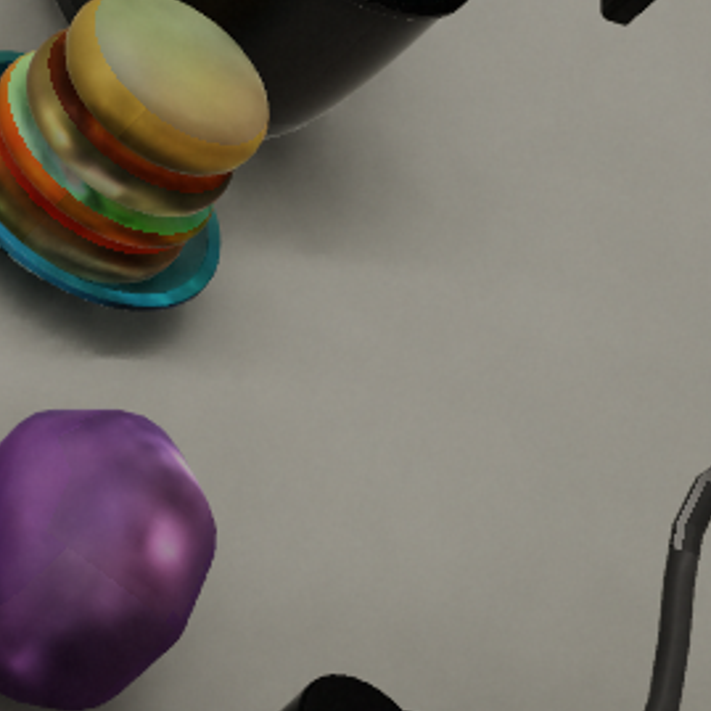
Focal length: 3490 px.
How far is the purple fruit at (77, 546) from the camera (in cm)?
87.2
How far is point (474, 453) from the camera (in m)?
1.052
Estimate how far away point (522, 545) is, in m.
1.035
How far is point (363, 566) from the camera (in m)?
0.987
